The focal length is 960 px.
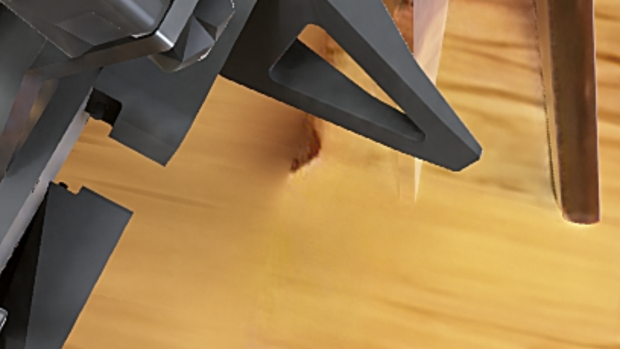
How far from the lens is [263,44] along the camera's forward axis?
0.258m

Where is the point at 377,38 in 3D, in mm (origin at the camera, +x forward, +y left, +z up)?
(238, -17, 33)

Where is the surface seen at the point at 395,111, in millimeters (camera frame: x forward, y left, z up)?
(269, -24, 18)

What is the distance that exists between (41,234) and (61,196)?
0.035 ft

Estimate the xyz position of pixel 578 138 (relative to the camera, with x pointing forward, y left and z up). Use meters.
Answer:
(0.992, -0.277, 0.037)

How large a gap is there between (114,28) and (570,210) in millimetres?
882

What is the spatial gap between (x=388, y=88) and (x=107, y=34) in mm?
116

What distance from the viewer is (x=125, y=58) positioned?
0.479ft

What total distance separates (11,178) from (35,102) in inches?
0.92

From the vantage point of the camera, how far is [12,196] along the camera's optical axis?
0.617 feet

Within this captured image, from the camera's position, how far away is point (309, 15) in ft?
0.779

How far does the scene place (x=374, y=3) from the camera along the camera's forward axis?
238 millimetres

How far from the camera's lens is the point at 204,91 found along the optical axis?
0.207m

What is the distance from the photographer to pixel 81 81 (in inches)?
7.85

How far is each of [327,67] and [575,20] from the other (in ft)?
2.673

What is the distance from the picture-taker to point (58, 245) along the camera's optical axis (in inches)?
9.23

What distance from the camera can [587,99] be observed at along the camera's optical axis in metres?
1.008
